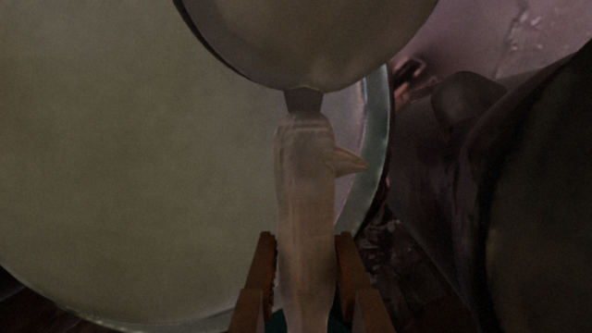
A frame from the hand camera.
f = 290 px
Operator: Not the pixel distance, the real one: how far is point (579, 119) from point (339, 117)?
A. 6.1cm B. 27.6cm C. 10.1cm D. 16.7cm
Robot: D
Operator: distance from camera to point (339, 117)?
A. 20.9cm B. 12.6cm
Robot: A
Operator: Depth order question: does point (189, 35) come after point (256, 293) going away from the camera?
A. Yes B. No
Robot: A
